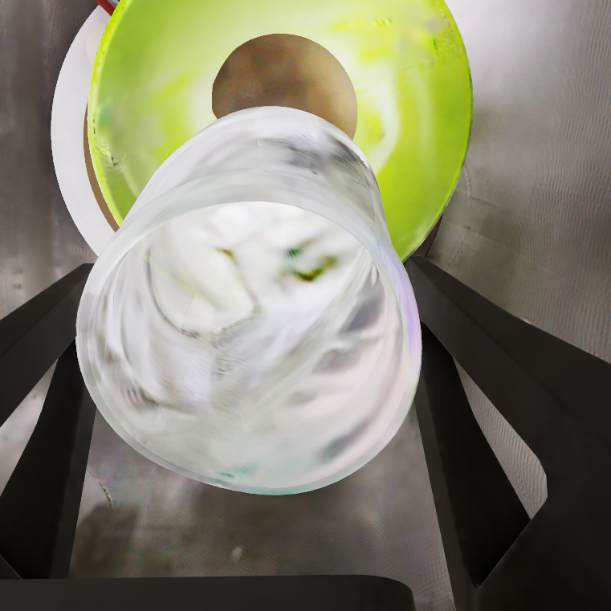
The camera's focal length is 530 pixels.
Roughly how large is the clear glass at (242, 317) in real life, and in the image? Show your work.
Real size ~ 8.4 cm
Endpoints: (185, 143), (300, 492)
Size in the image = sqrt((300 - 185)**2 + (492 - 143)**2) = 367 px
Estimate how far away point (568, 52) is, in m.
0.240
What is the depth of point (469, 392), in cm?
30.6
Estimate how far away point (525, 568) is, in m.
0.072
